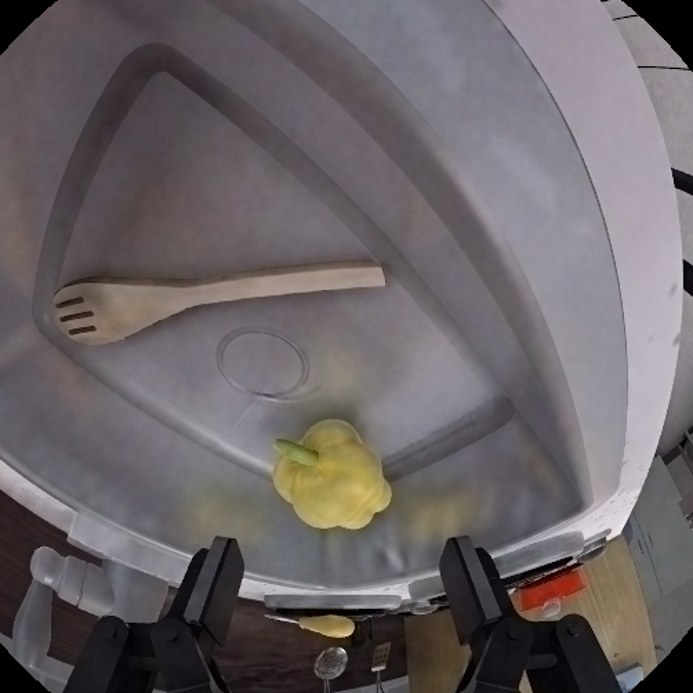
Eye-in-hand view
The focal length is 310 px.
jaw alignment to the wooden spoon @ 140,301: 75 millimeters to the left, 89 millimeters up
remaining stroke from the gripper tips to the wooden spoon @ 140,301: 26 millimeters
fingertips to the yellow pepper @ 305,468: 15 millimeters to the left, 16 millimeters up, 33 millimeters forward
